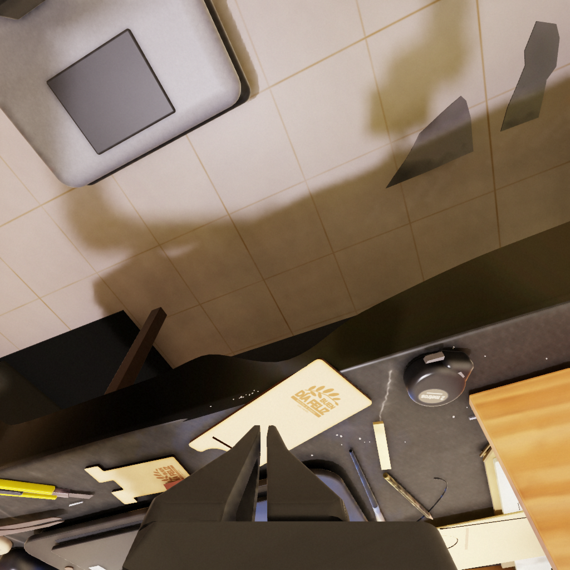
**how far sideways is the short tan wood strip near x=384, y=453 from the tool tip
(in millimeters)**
Right by 122 millimeters.

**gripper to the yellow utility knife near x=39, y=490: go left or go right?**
Left.

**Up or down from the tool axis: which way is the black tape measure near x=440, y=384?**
Down.

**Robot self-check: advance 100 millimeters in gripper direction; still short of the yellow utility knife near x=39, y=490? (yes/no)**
Yes.

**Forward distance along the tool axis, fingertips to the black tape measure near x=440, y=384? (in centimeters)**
12.5 centimeters.

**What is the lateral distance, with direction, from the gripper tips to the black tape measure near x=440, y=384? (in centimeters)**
Right by 14.4 centimeters.

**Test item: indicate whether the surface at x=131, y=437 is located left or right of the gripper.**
Left.

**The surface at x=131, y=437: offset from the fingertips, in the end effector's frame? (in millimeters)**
Left by 157 millimeters, down by 136 millimeters, forward by 180 millimeters.

